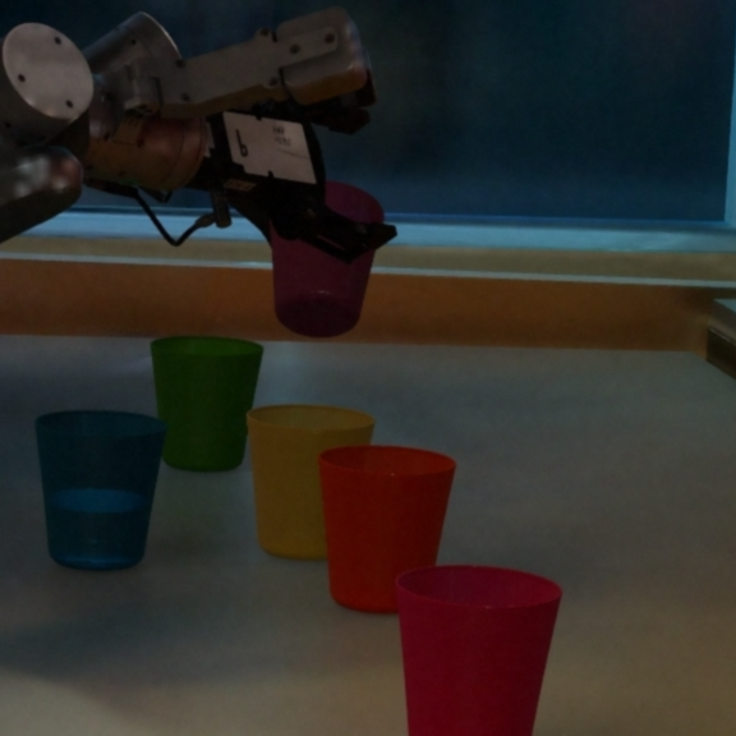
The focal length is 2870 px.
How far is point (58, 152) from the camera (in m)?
1.52
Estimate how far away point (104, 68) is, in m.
2.10
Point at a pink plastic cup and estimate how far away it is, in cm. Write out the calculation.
Pixel: (461, 642)
Edge pixels: (402, 650), (549, 650)
Size in the image = 549 - 402 = 147 px
Actual size: about 6.9 cm
Depth = focal length * actual size / size in the image = 2870 * 6.9 / 147 = 134.7 cm
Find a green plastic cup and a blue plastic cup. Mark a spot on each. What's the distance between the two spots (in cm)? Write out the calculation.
Green plastic cup: pixel (202, 418), depth: about 197.3 cm
Blue plastic cup: pixel (92, 501), depth: about 168.5 cm
Offset across the image: about 7.4 cm
Depth offset = 197.3 - 168.5 = 28.8 cm
Straight-line distance = sqrt(offset across the image^2 + depth offset^2) = sqrt(7.4^2 + 28.8^2) = 29.7 cm
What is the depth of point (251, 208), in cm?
202.8
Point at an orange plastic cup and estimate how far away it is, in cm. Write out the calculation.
Pixel: (395, 515)
Edge pixels: (325, 529), (442, 529)
Size in the image = 442 - 325 = 117 px
Actual size: about 6.6 cm
Depth = focal length * actual size / size in the image = 2870 * 6.6 / 117 = 161.9 cm
